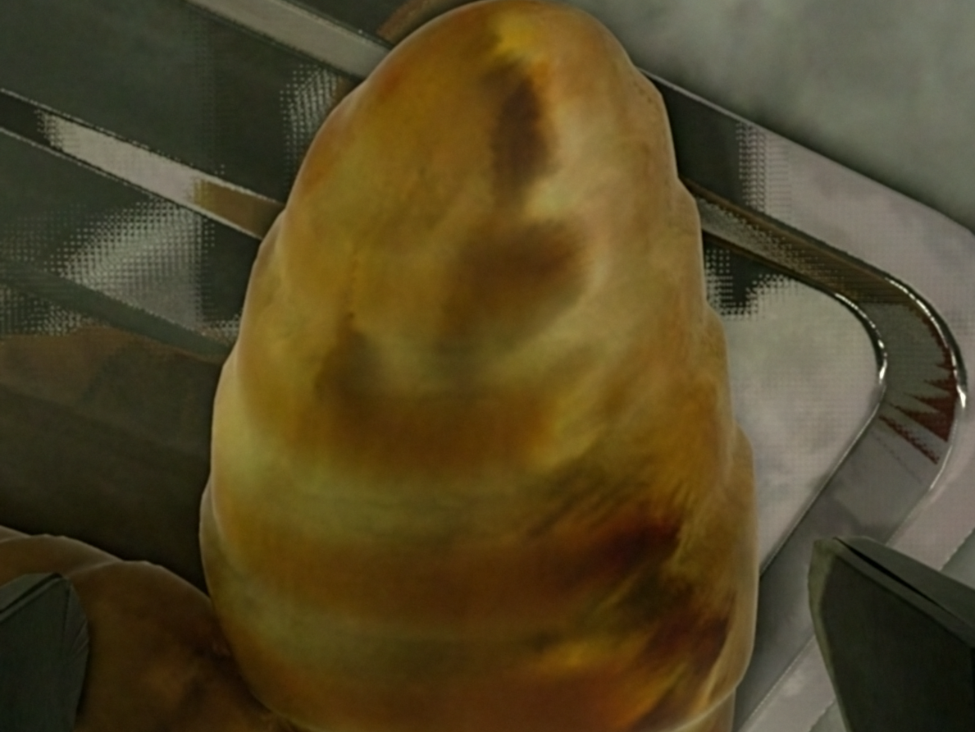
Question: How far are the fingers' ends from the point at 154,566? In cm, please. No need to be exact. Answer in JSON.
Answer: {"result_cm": 6}

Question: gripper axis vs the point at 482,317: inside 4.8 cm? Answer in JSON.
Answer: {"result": true}

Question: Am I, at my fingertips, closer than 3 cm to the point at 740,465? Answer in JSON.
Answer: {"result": false}

